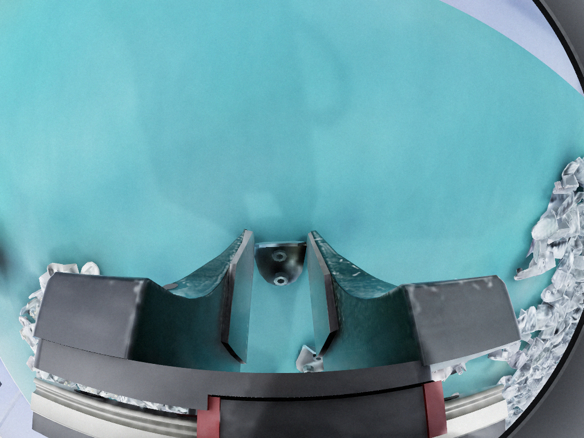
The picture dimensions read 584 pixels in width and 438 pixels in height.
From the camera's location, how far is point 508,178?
0.149 m

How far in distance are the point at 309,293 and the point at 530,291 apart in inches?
8.10

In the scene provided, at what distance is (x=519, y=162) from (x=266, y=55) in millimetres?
175

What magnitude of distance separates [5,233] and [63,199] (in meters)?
0.089

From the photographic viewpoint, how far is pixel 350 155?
14.2cm

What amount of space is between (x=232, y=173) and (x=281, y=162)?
0.026m

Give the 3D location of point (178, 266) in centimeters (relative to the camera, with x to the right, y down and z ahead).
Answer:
(-6.8, 2.8, 15.8)

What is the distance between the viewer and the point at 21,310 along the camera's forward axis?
0.508 ft

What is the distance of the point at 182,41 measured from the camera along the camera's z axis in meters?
0.117

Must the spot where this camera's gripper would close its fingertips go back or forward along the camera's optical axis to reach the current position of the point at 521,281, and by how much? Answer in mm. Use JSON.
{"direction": "forward", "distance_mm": 35}

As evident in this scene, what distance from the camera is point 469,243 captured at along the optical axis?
16.3 centimetres

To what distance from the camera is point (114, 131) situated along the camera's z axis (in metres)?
0.130

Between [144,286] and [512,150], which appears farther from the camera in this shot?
[512,150]

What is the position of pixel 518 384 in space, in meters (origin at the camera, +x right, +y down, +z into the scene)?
(0.261, 0.191, 0.211)

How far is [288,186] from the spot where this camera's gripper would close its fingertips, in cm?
2.3

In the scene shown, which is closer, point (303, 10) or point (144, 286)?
point (144, 286)

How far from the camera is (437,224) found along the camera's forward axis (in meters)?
0.157

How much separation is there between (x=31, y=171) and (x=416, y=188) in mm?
249

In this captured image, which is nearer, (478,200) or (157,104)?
(157,104)

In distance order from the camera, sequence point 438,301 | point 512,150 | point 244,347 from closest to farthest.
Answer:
point 438,301
point 244,347
point 512,150

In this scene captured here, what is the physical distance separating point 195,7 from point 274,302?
17.6cm

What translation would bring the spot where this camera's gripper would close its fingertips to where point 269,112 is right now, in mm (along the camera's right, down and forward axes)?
(-4, -58, -12)

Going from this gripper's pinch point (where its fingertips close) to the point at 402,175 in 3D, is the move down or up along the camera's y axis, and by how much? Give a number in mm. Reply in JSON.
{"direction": "up", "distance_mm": 29}

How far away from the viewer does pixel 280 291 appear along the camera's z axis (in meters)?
0.167

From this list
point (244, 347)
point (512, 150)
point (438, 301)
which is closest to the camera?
point (438, 301)

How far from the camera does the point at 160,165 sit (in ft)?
0.454

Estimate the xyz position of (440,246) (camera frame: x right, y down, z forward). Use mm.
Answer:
(95, 18, 163)
